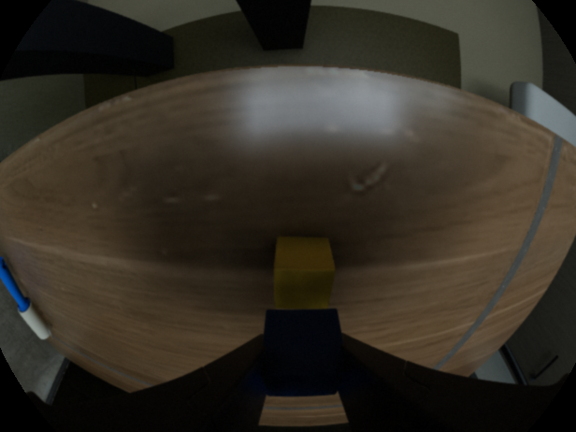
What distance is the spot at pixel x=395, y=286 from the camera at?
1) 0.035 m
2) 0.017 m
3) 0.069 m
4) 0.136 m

4) 0.136 m

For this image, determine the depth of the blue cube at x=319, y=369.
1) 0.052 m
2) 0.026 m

1) 0.052 m

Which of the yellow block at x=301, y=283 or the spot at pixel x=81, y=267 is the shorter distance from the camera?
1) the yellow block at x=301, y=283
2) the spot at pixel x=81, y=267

1) the yellow block at x=301, y=283

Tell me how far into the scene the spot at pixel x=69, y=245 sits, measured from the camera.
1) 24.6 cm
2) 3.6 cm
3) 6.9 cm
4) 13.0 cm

4) 13.0 cm

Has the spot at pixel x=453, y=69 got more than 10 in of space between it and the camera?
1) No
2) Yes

2) Yes

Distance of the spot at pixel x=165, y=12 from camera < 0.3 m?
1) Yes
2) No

2) No

